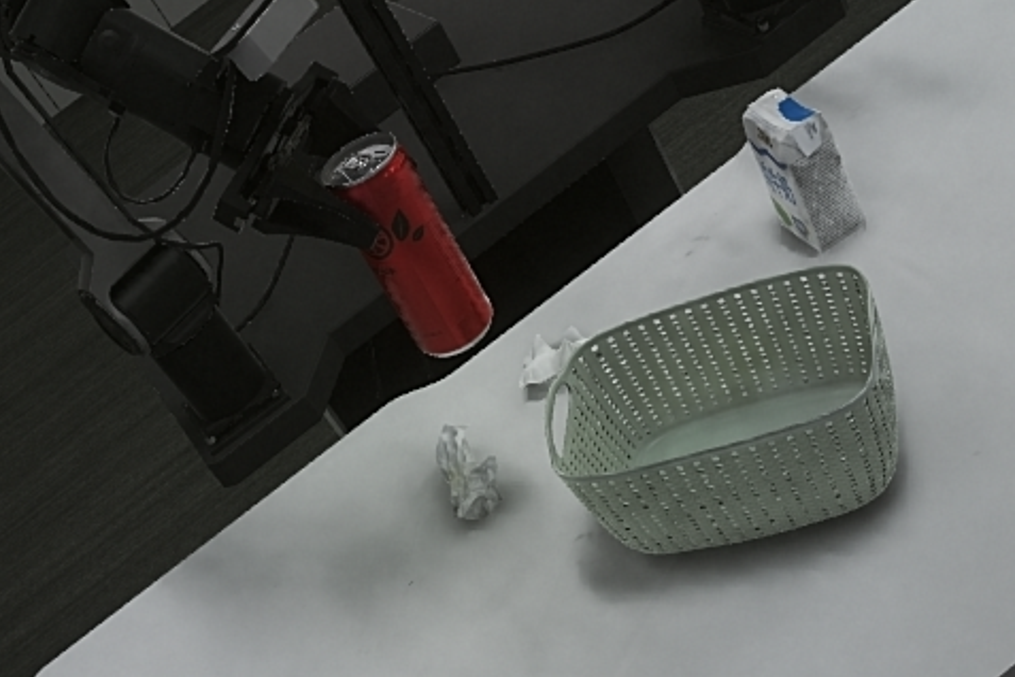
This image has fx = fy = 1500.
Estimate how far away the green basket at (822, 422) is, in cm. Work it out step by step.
Actual size ≈ 21.5 cm
Edge pixels: (551, 460), (891, 375)
Size in pixels = √((891 - 551)² + (460 - 375)²) = 350 px
Distance = focal length · actual size / size in pixels = 1500 · 21.5 / 350 = 92.1 cm
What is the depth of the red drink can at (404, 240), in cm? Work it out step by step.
Actual size ≈ 15.3 cm
Edge pixels: (350, 142), (465, 350)
Size in pixels = √((465 - 350)² + (350 - 142)²) = 238 px
Distance = focal length · actual size / size in pixels = 1500 · 15.3 / 238 = 96.4 cm
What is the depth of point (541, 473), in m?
1.101
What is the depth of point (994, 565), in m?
0.841
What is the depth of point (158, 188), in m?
1.836
